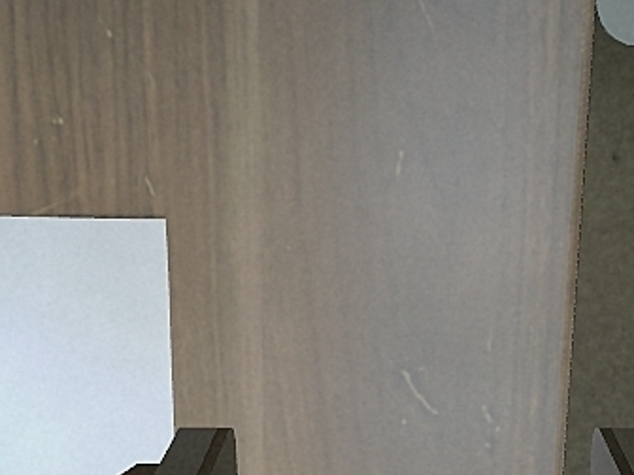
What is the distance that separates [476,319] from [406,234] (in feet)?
0.129

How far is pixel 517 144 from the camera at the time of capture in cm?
39.0

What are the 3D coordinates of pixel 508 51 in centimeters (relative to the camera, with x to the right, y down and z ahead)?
(6.3, -6.1, 38.4)

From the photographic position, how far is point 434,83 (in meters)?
0.387

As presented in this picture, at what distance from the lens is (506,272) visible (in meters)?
0.400

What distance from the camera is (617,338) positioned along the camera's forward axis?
4.269 feet

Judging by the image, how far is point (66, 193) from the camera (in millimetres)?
402

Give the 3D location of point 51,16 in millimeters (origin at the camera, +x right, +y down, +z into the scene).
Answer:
(-85, -71, 389)

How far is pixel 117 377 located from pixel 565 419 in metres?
0.161

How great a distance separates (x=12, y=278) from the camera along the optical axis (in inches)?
16.07

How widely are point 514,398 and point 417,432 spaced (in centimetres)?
3.7

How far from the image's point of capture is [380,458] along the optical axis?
418 mm

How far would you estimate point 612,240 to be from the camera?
50.25 inches

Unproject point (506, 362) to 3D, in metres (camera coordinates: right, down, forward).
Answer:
(0.067, 0.045, 0.408)

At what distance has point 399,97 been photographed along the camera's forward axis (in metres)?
0.389
